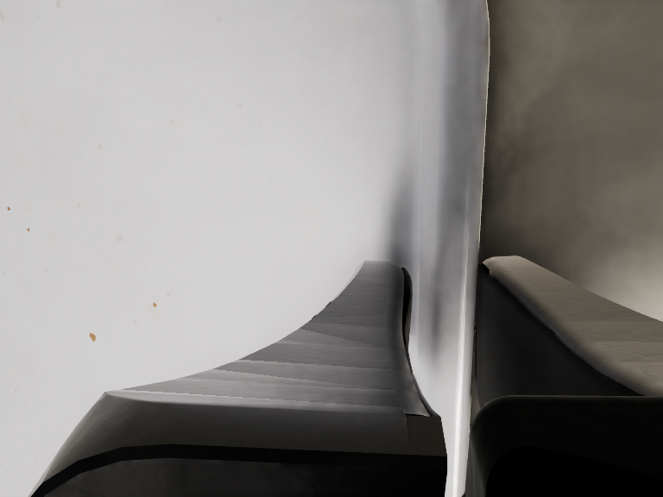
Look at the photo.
Quick check: how far is the point at x=584, y=59 from the point at x=303, y=208, in centimetres? Answer in JSON.
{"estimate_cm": 5.3}

Quick check: how far is the point at x=154, y=289 from the point at x=489, y=231, in centimetres? Answer in JSON.
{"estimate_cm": 7.6}

Quick check: how far is the point at x=333, y=484 from the point at x=428, y=167, in centimetres? Answer in JSON.
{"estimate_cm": 6.9}

For this image, determine the depth of the point at x=584, y=59. [centimetres] Answer in JSON.
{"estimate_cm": 9.4}

Please verify whether the lens is less than 8.3 centimeters from the point at x=154, y=289. Answer in JSON.
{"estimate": false}

Which of these is closer to the viewer: the point at x=333, y=484 or the point at x=489, y=231? Answer in JSON.
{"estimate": "point at x=333, y=484"}

Distance of the point at x=303, y=208 from the lens, in centimetres? Answer in JSON.
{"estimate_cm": 12.2}

distance from camera to the point at x=200, y=314, in centimetres? Answer in JSON.
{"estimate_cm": 14.4}

